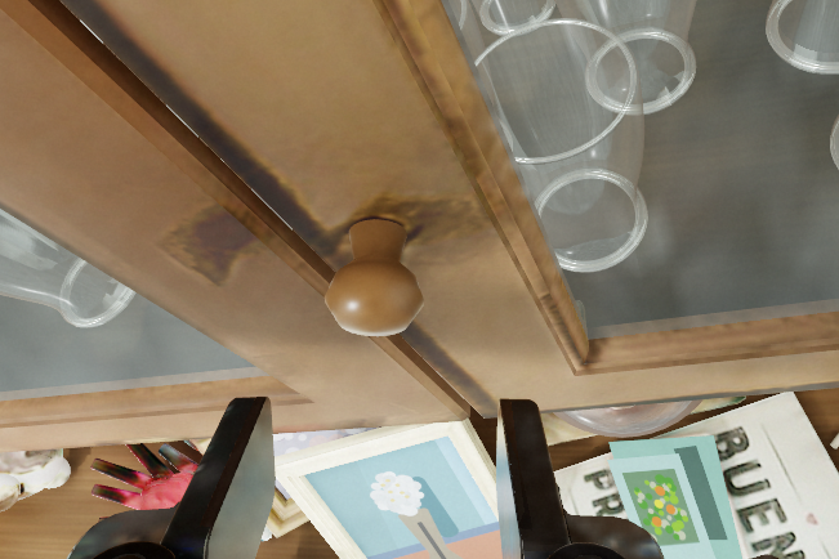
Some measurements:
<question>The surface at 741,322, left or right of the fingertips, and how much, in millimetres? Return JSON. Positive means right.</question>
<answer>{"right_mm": 127}</answer>
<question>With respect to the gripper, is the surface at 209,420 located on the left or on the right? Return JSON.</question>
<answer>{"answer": "left"}</answer>
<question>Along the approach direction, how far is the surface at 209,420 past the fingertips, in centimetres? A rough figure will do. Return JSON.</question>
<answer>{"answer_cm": 20}</answer>
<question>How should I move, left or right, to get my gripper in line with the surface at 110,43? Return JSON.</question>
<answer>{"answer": "left"}</answer>
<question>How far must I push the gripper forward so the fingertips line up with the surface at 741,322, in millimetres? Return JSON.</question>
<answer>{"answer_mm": 140}</answer>
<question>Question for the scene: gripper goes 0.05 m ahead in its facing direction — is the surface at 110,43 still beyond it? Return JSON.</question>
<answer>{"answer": false}</answer>
